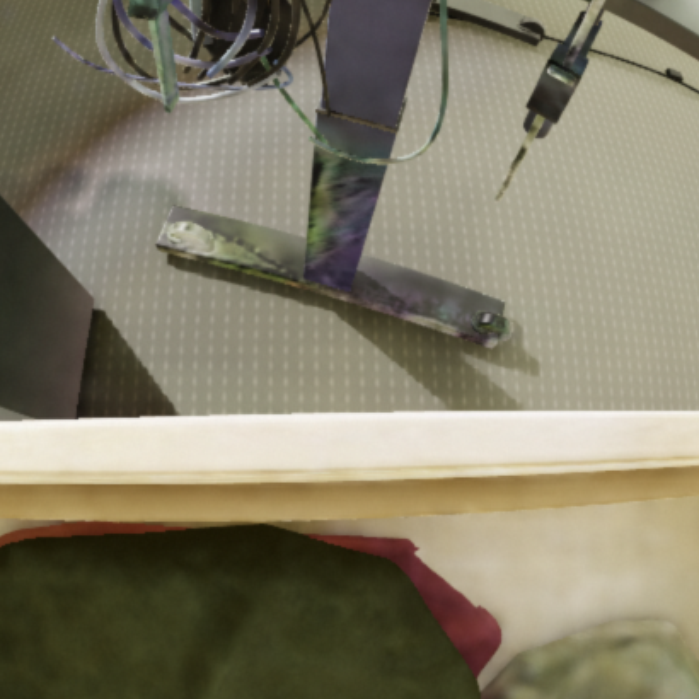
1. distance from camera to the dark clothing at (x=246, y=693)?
From the viewpoint of this photo, the dark clothing at (x=246, y=693) is 178mm away.
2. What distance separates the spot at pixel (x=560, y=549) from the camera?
From the viewpoint of this photo, the spot at pixel (x=560, y=549) is 321mm away.
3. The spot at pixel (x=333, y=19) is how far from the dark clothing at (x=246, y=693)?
The Euclidean distance from the dark clothing at (x=246, y=693) to the spot at pixel (x=333, y=19) measures 456mm.
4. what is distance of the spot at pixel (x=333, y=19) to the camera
Looking through the camera, the spot at pixel (x=333, y=19) is about 393mm away.
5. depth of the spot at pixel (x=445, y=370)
The camera depth at the spot at pixel (x=445, y=370) is 942mm.
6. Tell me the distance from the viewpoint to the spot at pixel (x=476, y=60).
The distance between the lens and the spot at pixel (x=476, y=60) is 1169mm.
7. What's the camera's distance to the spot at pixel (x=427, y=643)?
Looking through the camera, the spot at pixel (x=427, y=643) is about 236mm away.
